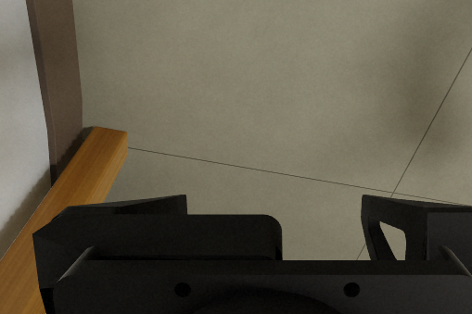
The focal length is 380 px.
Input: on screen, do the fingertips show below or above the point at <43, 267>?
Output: above
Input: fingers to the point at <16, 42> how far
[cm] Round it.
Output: 39
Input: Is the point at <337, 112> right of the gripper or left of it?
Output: right
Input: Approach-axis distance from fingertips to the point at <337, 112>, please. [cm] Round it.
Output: 43
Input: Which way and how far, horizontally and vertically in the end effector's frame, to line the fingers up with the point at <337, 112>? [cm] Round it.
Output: 10 right / 4 down
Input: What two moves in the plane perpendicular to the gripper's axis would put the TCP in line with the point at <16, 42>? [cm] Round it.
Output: 29 left / 8 up
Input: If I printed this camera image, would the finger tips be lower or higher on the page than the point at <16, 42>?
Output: lower
